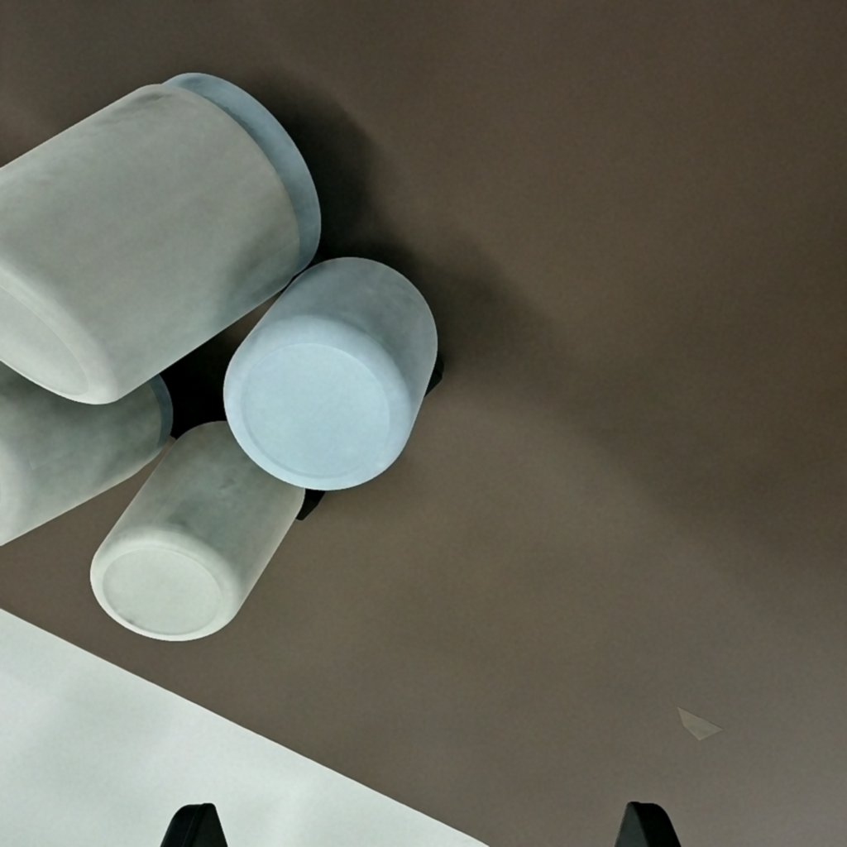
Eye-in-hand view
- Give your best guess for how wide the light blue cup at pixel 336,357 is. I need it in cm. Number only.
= 5.6
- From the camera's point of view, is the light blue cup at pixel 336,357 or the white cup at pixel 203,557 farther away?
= white cup
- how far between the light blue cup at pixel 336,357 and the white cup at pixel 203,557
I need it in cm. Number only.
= 9.9
